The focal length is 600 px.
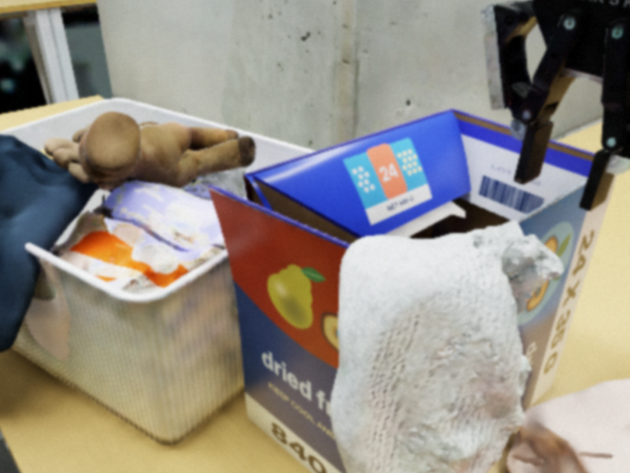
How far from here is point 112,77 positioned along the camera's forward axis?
1.266m

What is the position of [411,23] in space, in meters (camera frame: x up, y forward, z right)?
(0.266, 0.756, 0.121)

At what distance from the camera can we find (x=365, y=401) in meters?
0.312

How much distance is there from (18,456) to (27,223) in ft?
0.634

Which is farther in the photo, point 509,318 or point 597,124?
point 597,124

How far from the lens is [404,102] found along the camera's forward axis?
2.644 ft

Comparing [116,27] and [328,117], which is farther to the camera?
[116,27]

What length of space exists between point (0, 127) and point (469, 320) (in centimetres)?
112.8

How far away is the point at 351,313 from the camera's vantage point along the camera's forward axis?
12.18 inches

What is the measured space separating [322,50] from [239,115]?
0.771 feet

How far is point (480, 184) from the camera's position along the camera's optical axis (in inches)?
21.13

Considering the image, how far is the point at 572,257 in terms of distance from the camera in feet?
1.506

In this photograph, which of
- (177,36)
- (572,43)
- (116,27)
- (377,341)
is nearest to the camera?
(377,341)

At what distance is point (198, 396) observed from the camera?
495mm

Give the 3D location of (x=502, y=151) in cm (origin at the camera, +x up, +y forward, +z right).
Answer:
(7.3, 51.6, 16.1)

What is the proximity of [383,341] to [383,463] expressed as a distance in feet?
0.266

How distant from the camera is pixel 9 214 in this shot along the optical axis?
1.636 feet
